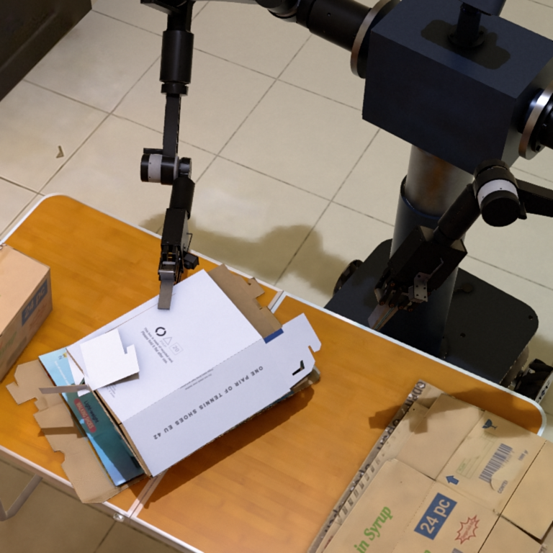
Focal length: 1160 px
As far as I can tell, the spot at pixel column 422, row 96 is 217 cm from the camera.
As far as I can tell, the white shoe box at column 209, row 387 is 215 cm from the camera.
As far as I can tell, the spot at pixel column 423, row 530 is 206 cm from the camera.
As far as I can tell, the spot at pixel column 320, row 94 is 385 cm from the camera.
As far as I can tell, the spot at pixel column 152, row 413 is 211 cm from the camera.
